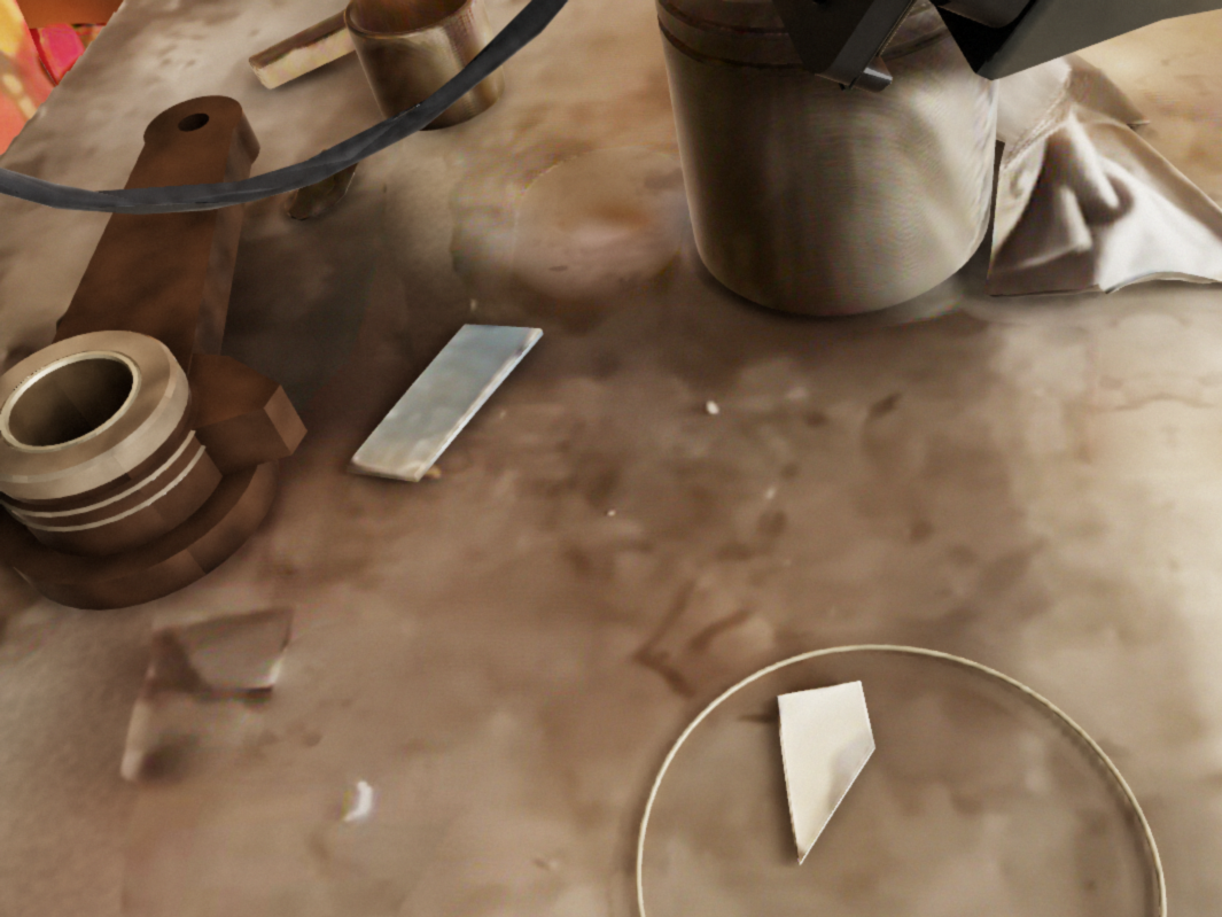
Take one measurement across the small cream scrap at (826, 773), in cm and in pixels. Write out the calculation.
Real span ≈ 2.1 cm
Endpoints: (785, 779), (862, 768)
Span in the image = sqrt((862 - 785)^2 + (779 - 768)^2) = 78 px
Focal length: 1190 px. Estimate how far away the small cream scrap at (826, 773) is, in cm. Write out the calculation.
Distance = focal length * real span / span in the image = 1190 * 2.1 / 78 = 32.0 cm
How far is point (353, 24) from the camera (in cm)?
50.9
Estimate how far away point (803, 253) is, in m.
0.400
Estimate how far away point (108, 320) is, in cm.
41.5
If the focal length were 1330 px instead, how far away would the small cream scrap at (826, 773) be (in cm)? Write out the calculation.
Distance = focal length * real span / span in the image = 1330 * 2.1 / 78 = 35.8 cm
